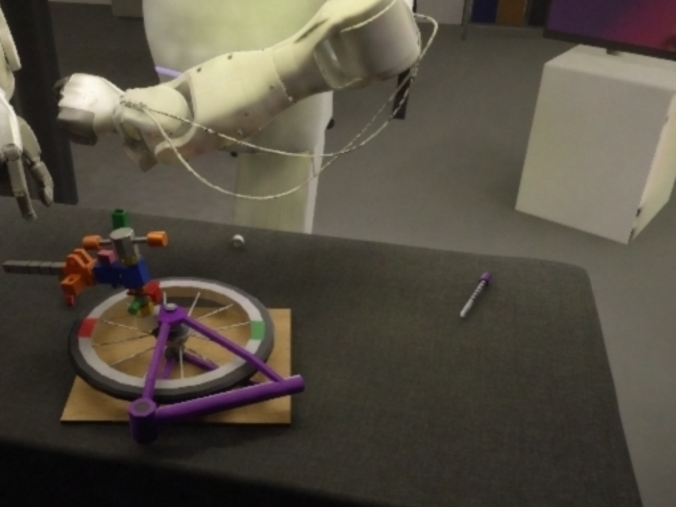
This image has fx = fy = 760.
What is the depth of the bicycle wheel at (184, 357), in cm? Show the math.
Physical size: about 29.7 cm
Opposite edges: (74, 370), (289, 345)
Apparent size = sqrt((289 - 74)^2 + (370 - 345)^2) = 216 px
Distance = focal length * physical size / apparent size = 760 * 29.7 / 216 = 104.5 cm
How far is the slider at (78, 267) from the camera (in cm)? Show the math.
Physical size: about 6.0 cm
Opposite edges: (78, 249), (78, 294)
Apparent size = 294 - 249 = 45 px
Distance = focal length * physical size / apparent size = 760 * 6.0 / 45 = 101.3 cm
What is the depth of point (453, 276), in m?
1.248
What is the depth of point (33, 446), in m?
0.916
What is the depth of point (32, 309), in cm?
115.1
